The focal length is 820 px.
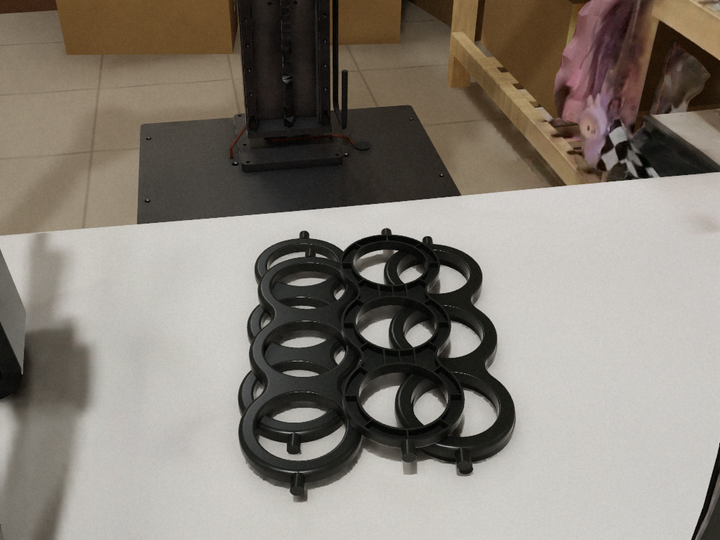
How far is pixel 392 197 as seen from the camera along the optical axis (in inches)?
51.06

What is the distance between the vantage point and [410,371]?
1.406 feet

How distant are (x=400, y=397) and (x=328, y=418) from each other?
0.124 feet

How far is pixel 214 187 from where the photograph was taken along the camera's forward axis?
4.305 feet

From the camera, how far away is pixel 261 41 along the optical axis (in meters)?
1.302

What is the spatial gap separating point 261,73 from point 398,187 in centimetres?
28.9

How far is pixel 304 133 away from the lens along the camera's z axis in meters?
1.365

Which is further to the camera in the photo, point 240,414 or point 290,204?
point 290,204

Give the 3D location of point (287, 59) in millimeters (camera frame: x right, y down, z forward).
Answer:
(-113, -331, 1297)

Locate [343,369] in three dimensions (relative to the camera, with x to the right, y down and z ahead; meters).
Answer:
(-0.009, 0.052, 0.432)

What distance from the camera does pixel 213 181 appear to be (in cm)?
132.6

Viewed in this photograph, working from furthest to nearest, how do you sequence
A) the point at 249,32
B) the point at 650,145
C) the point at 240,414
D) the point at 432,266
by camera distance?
the point at 650,145
the point at 249,32
the point at 432,266
the point at 240,414

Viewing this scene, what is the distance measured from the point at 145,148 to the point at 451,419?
112.8cm

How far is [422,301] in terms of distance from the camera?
47.5 cm

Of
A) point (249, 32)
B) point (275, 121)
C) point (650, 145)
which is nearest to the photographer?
point (249, 32)

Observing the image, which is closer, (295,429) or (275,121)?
(295,429)

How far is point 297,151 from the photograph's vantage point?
138.0 cm

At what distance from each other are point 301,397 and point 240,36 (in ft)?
3.137

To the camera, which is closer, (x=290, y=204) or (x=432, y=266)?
(x=432, y=266)

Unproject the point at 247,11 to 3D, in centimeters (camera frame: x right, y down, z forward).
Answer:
(-16.8, -38.7, 123.3)

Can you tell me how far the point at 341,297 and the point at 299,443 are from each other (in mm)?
106

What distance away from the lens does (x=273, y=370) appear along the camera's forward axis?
16.93 inches

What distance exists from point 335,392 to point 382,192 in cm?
91.1
